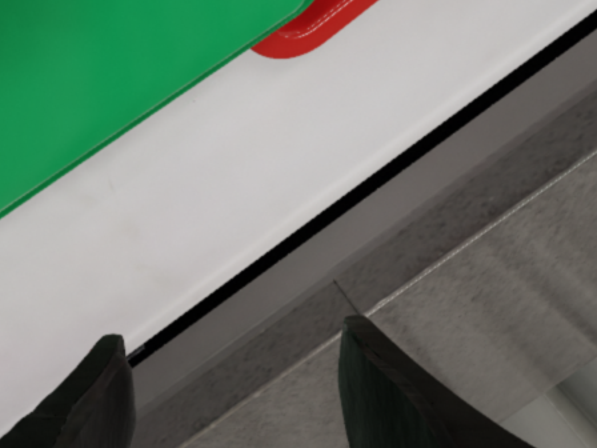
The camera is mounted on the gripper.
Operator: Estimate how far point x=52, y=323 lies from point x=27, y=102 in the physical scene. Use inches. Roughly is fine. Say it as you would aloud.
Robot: Nine inches.
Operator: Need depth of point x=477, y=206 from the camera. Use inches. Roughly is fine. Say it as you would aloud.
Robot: Seventeen inches.
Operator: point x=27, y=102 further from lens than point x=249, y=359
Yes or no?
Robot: No.
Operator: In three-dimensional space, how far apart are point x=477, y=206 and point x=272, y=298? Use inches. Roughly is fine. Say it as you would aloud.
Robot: Seven inches.
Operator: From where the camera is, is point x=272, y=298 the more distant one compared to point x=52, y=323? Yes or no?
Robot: Yes.
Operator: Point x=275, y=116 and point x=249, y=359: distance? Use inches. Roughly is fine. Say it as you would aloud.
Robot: Seven inches.
